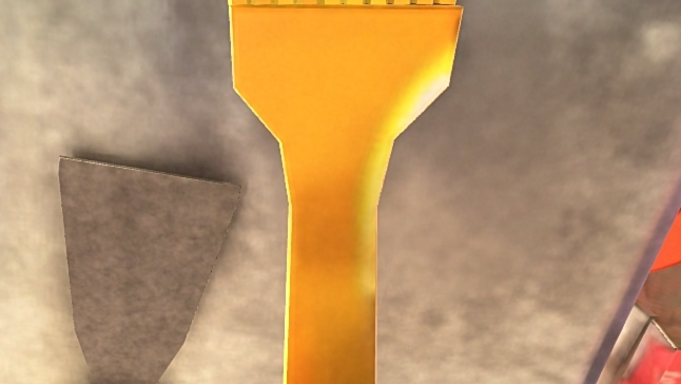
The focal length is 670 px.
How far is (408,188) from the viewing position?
152 mm

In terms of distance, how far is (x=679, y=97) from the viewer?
0.15m

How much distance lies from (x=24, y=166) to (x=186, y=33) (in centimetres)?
4.7

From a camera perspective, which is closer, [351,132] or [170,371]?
[351,132]

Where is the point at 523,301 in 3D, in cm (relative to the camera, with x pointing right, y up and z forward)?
(4.5, -2.7, 17.2)

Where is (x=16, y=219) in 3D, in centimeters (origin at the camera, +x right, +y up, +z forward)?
(-7.3, -0.6, 14.5)

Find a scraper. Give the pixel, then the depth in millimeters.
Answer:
(116, 281), 148 millimeters

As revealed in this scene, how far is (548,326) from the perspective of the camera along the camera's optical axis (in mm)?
177

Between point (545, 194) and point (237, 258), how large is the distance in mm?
72

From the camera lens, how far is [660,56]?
14.2cm

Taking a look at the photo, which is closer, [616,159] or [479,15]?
[479,15]

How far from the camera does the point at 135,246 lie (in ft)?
0.47

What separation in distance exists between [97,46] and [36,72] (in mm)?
14

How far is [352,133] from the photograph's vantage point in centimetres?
9.2

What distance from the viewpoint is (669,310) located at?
0.71 meters

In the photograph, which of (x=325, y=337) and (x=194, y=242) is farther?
(x=194, y=242)

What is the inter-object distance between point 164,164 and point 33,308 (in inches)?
2.08

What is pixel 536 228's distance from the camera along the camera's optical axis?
16.1 centimetres
